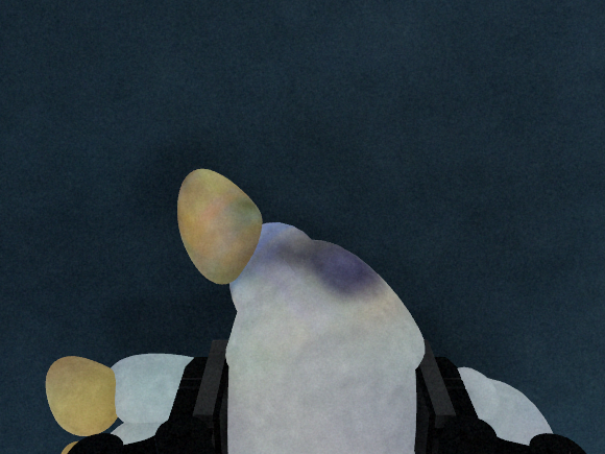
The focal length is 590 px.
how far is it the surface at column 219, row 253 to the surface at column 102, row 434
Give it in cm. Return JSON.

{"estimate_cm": 5.3}

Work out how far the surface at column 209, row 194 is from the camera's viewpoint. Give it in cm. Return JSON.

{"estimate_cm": 15.9}

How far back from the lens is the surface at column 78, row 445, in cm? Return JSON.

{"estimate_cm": 13.4}

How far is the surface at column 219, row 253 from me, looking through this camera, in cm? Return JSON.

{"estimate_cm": 15.9}

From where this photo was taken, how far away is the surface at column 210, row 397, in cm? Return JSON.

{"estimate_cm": 15.1}

